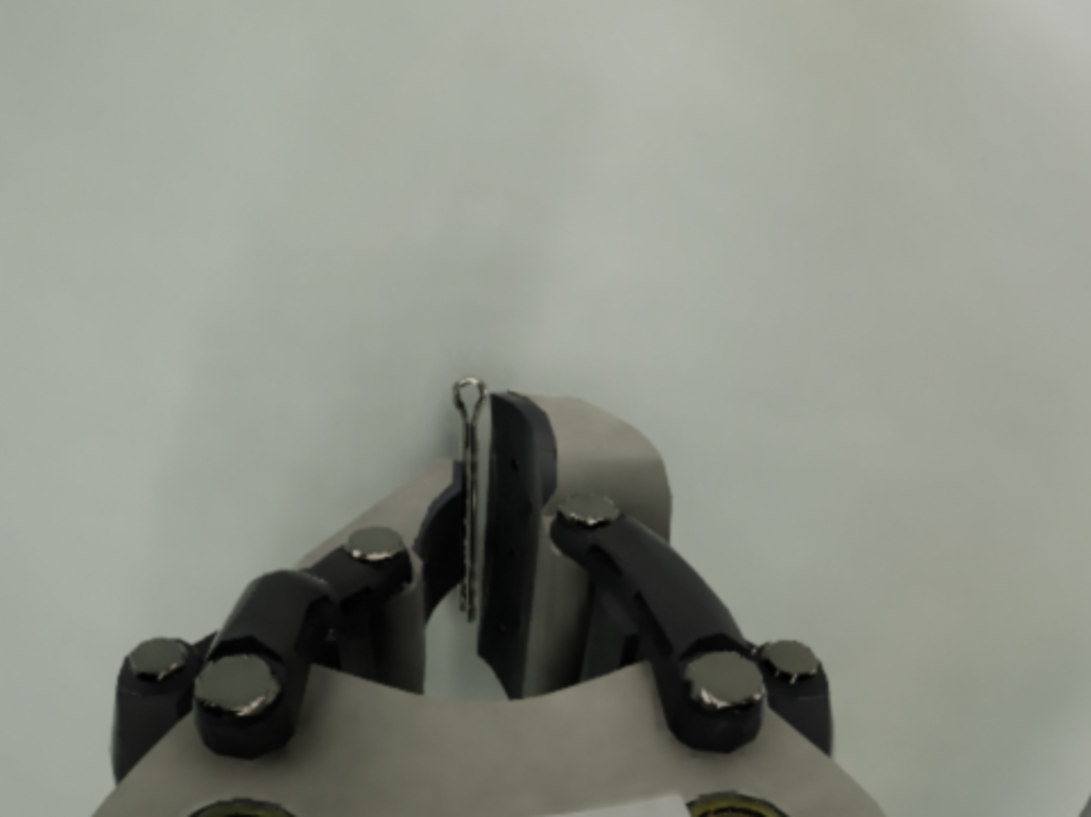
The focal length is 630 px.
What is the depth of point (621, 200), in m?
0.142
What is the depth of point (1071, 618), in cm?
14.1
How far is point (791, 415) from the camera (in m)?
0.142
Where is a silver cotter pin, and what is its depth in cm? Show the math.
Pixel: (460, 383)
Opposite edges: (469, 376), (469, 621)
Apparent size = 621 − 376 = 245 px
Actual size ≈ 5.4 cm
Depth = focal length × actual size / apparent size = 630 × 5.4 / 245 = 13.9 cm
